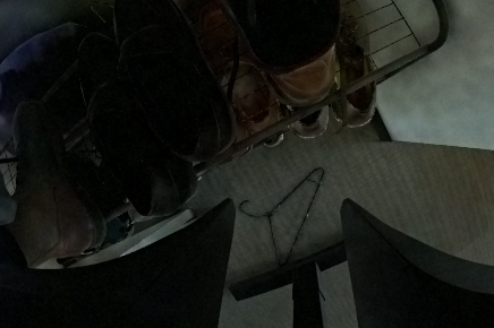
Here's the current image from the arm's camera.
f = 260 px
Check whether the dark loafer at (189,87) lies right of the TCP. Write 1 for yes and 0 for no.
0
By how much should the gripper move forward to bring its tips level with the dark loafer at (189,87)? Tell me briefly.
Approx. 165 mm.
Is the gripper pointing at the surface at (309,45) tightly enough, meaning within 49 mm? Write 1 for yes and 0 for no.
1
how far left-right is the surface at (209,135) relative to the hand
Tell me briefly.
Should be 81 mm to the left.
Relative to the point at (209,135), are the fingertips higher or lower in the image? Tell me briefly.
The fingertips are lower in the image.
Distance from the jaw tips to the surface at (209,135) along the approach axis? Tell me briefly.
127 mm or so.
